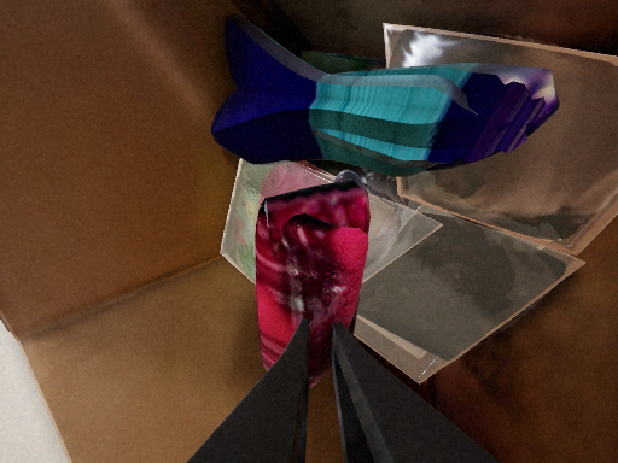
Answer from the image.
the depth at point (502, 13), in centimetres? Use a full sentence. Measured from the camera, point (502, 13) is 11.2 cm away.
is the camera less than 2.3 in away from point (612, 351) Nope
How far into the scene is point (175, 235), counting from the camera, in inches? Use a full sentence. The distance from the camera to point (175, 235) is 8.5 in.
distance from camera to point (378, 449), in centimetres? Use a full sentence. The estimated depth of point (378, 449) from the camera is 3.6 cm.
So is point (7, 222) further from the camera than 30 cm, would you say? Nope
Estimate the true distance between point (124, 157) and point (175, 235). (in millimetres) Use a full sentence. A straight line from point (124, 157) to point (175, 235) would be 93 mm long.
